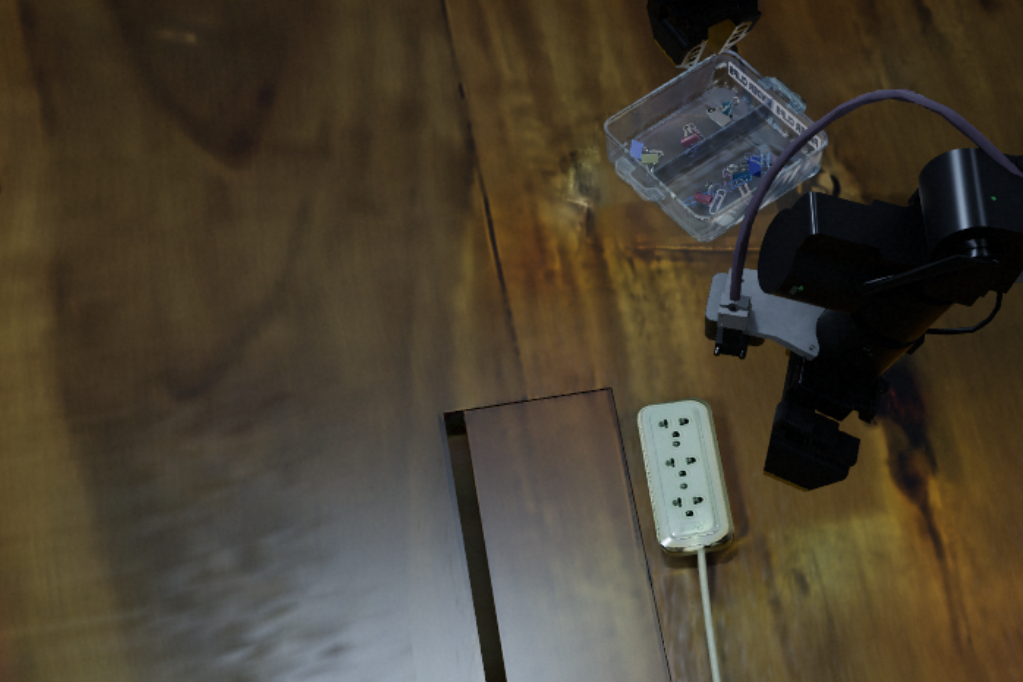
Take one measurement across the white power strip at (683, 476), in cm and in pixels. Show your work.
True span ≈ 6.2 cm
Opposite edges: (648, 483), (722, 470)
Apparent span = √((722 - 648)² + (483 - 470)²) = 75 px
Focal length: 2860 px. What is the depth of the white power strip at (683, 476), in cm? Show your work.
Depth = focal length · true span / apparent span = 2860 · 6.2 / 75 = 236.4 cm
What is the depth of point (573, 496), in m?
2.355
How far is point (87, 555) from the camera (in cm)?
235.9
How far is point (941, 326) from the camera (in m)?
2.431
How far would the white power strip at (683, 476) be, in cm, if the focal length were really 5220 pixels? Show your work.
Depth = focal length · true span / apparent span = 5220 · 6.2 / 75 = 431.5 cm
